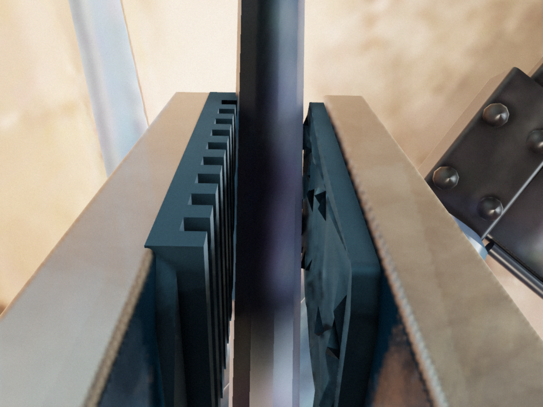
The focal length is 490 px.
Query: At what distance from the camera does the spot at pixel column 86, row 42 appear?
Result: 0.258 m
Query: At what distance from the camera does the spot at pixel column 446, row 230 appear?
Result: 0.036 m
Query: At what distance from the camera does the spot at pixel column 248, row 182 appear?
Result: 0.062 m
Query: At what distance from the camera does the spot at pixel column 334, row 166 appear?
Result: 0.048 m
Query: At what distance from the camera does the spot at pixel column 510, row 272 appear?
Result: 0.195 m
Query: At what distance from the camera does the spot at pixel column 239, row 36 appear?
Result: 0.066 m
